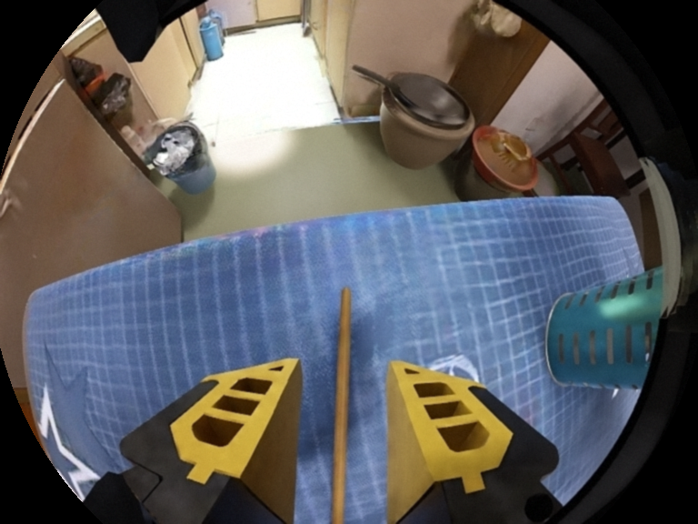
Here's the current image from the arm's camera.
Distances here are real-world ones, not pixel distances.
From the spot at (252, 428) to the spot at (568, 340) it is 181 millimetres.
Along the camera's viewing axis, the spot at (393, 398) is 72 millimetres out.
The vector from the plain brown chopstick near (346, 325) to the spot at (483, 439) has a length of 89 millimetres.
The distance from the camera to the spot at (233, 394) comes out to 54 millimetres.
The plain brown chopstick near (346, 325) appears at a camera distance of 122 millimetres.
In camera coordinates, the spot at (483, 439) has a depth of 38 millimetres.
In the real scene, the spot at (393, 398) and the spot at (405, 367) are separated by 12 millimetres, point to point.
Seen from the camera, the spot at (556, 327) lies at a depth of 127 millimetres.
